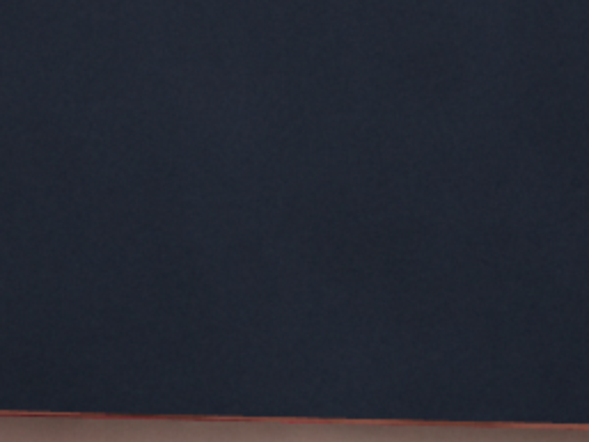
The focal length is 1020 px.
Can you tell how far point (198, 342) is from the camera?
0.169 meters.
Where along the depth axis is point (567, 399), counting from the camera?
0.166 meters.
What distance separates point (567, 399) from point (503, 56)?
0.056 meters.
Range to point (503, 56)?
0.161 meters.
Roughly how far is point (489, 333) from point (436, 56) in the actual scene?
0.046 meters.
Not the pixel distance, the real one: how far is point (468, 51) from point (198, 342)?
0.064 meters.
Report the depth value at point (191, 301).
0.168 meters.
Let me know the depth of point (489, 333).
0.166 meters.
